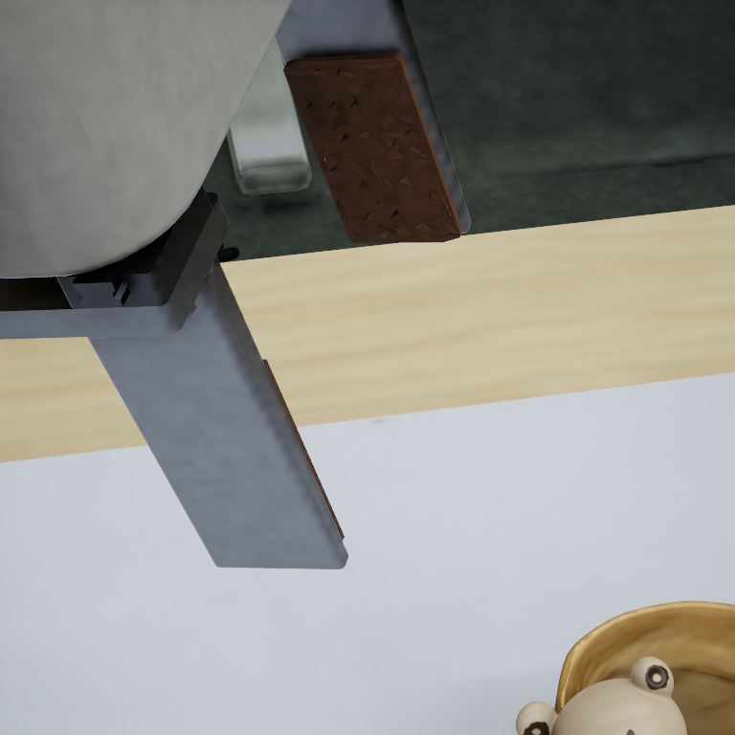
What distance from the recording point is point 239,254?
5.820 feet

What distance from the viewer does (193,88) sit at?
355mm

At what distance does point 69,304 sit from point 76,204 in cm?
2.4

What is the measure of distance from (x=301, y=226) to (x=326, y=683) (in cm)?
120.1

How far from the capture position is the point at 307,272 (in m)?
0.763

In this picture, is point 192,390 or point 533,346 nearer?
point 192,390

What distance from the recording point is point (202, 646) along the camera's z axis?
2.041 feet

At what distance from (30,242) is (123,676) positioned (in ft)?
0.937

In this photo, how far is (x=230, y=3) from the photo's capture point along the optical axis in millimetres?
367

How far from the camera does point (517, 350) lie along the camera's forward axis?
2.423 ft

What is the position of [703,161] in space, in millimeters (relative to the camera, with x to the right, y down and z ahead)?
(272, -167, 1869)

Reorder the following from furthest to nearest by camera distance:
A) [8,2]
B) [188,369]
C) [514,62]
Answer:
[514,62]
[188,369]
[8,2]

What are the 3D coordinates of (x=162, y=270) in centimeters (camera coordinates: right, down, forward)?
(-3.1, -1.5, 35.3)

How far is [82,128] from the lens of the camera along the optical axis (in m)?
0.335

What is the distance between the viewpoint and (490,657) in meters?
0.622

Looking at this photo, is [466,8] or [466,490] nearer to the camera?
[466,490]

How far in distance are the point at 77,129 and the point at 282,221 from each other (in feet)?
4.823

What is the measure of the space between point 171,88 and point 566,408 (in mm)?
357

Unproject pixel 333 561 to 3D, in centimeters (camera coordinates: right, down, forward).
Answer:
(-0.6, 3.6, 42.6)

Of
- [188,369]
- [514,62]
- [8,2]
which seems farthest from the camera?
[514,62]

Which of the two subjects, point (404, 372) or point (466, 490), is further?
point (404, 372)

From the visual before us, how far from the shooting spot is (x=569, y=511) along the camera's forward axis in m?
0.661
